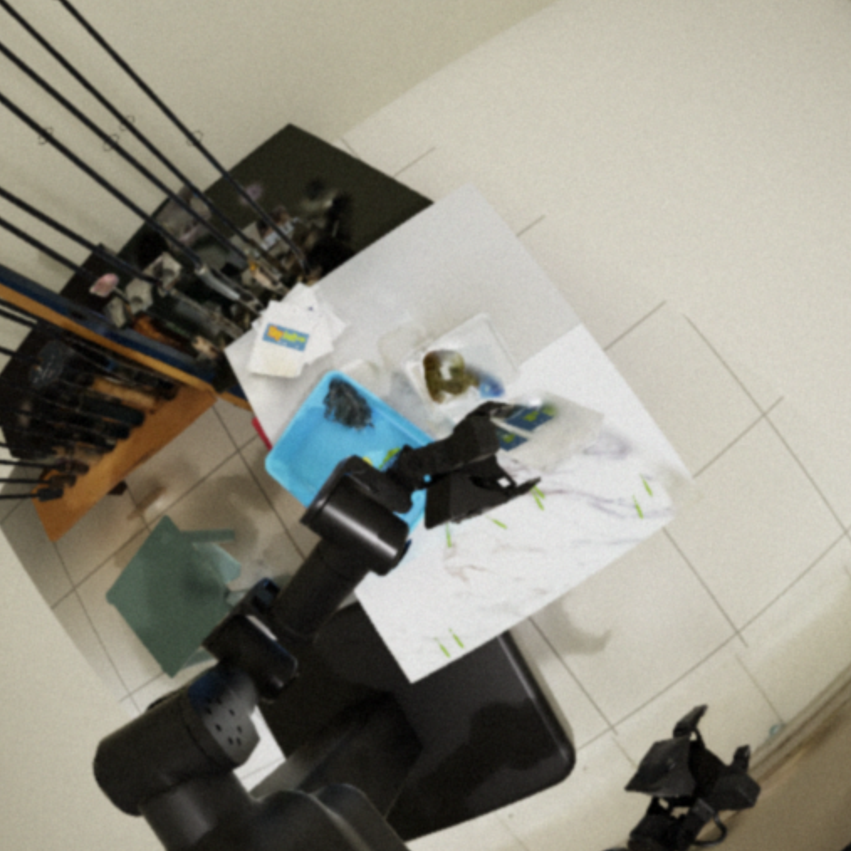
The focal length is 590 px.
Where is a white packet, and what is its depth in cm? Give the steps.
Pixel: (281, 355)
Edge pixels: (270, 373), (295, 307)
Size in the image = √((295 − 270)² + (373 − 307)²) = 71 px
Actual size ≈ 14.0 cm
Distance from the camera = focal length × actual size / size in the image = 590 × 14.0 / 71 = 116.3 cm
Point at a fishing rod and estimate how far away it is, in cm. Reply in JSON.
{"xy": [224, 324], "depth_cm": 110.5}
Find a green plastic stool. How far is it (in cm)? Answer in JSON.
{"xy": [165, 586], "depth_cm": 125.0}
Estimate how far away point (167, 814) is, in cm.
37.8
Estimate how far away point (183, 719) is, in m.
0.418
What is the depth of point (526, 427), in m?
1.013
